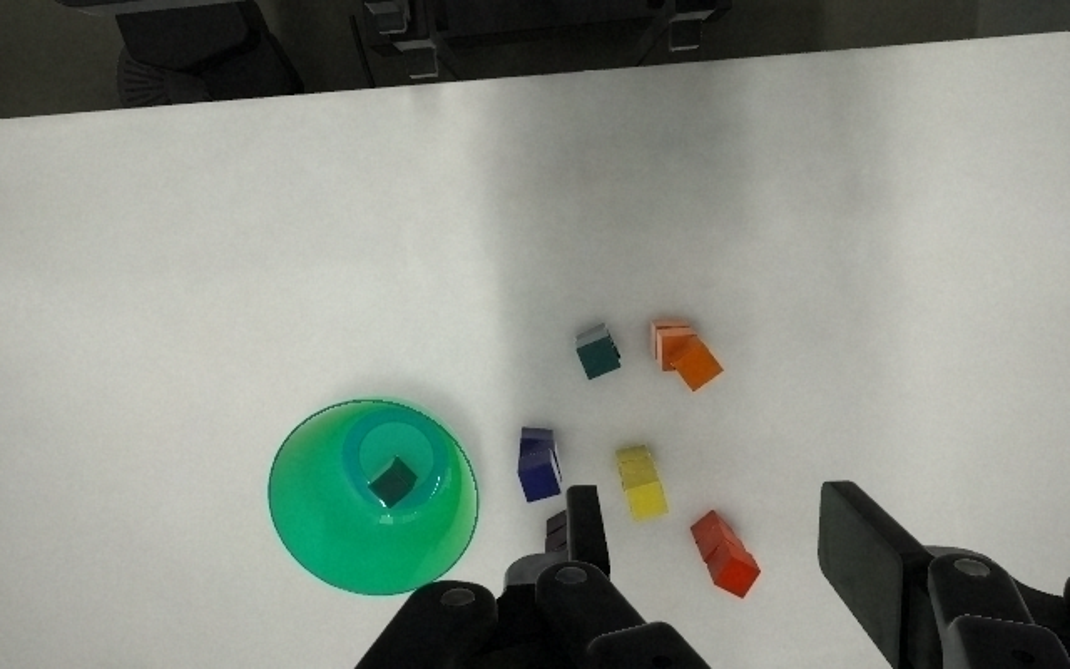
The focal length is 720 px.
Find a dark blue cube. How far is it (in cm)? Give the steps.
Position in the image: (535, 480)
Endpoints: (532, 455), (545, 498)
Size in the image = √((545 - 532)² + (498 - 455)²) = 45 px
True size ≈ 3.2 cm
Distance from the camera = focal length · true size / size in the image = 720 · 3.2 / 45 = 51.2 cm
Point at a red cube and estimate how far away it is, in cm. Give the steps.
Position in the image: (729, 571)
Endpoints: (711, 558), (755, 580)
Size in the image = √((755 - 711)² + (580 - 558)²) = 49 px
True size ≈ 3.5 cm
Distance from the camera = focal length · true size / size in the image = 720 · 3.5 / 49 = 51.4 cm
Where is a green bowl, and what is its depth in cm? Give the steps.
Position in the image: (437, 531)
Endpoints: (275, 530), (471, 464)
Size in the image = √((471 - 275)² + (530 - 464)²) = 207 px
True size ≈ 14.9 cm
Distance from the camera = focal length · true size / size in the image = 720 · 14.9 / 207 = 51.8 cm
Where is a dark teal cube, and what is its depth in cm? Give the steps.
Position in the image: (601, 348)
Endpoints: (589, 336), (605, 373)
Size in the image = √((605 - 589)² + (373 - 336)²) = 40 px
True size ≈ 3.0 cm
Distance from the camera = focal length · true size / size in the image = 720 · 3.0 / 40 = 54.0 cm
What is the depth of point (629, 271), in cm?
55.4
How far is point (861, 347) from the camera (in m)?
0.563
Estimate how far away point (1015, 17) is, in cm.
100.9
